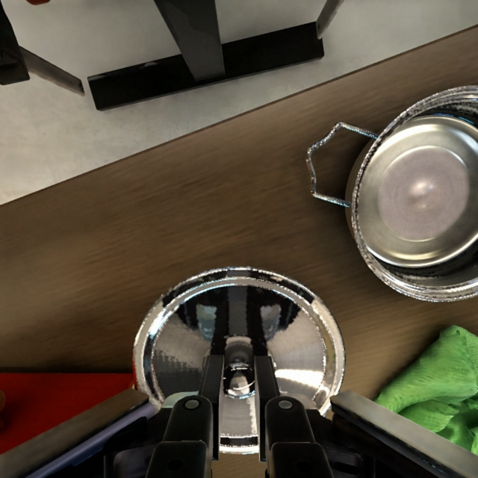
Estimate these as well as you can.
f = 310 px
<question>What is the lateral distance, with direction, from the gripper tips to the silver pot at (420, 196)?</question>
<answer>About 100 mm to the right.</answer>
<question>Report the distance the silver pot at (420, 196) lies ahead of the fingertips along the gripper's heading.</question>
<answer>37 mm along the approach axis.</answer>
